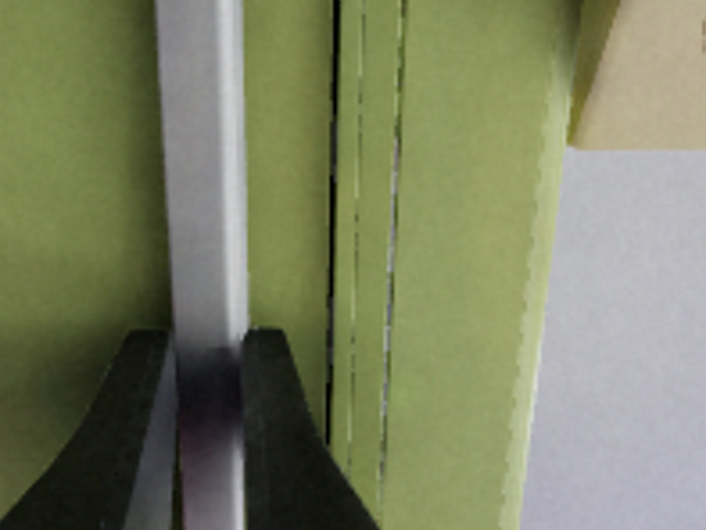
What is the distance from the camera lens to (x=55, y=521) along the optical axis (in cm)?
11.9

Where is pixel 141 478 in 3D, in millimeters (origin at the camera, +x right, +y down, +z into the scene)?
(-26, 26, 130)

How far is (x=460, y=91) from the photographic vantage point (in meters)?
0.141

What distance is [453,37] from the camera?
0.450ft

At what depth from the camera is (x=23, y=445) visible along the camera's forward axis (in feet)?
0.554

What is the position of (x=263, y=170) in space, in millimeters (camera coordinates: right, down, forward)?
(-13, -14, 147)

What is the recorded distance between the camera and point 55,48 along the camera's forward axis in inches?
5.38

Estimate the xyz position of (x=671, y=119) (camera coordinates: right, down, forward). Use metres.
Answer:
(0.044, -0.020, 0.146)

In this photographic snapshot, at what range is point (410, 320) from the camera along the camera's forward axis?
0.520 ft

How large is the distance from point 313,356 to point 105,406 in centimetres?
3.8

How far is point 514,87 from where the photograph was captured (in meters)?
0.141

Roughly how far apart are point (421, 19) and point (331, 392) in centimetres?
6.2

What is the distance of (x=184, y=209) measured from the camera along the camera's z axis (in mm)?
143

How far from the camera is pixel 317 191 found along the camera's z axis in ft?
0.491
